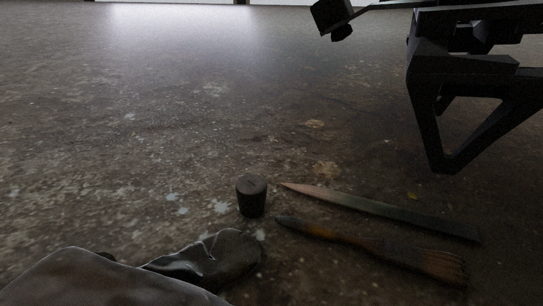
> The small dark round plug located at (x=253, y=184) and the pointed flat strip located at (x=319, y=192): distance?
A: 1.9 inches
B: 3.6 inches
B
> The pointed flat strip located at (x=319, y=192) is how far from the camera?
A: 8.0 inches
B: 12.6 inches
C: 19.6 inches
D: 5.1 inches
B
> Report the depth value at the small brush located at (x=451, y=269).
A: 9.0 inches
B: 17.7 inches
A
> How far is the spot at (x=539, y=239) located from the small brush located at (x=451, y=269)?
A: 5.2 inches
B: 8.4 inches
A
